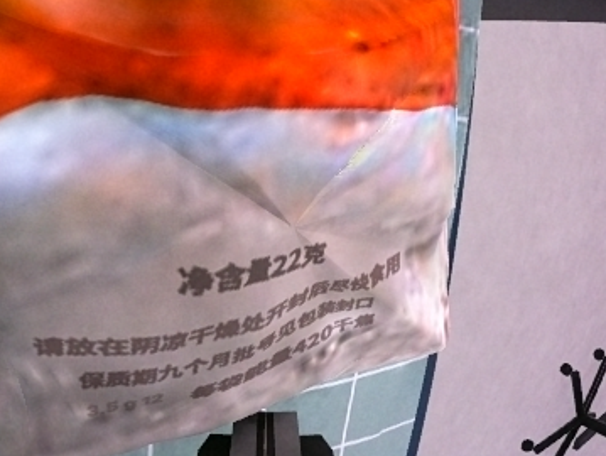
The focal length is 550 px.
point <191, 293> z-depth: 0.085 meters
point <323, 86> z-depth: 0.088 meters
point <61, 211> z-depth: 0.075 meters
point <380, 188> z-depth: 0.103 meters
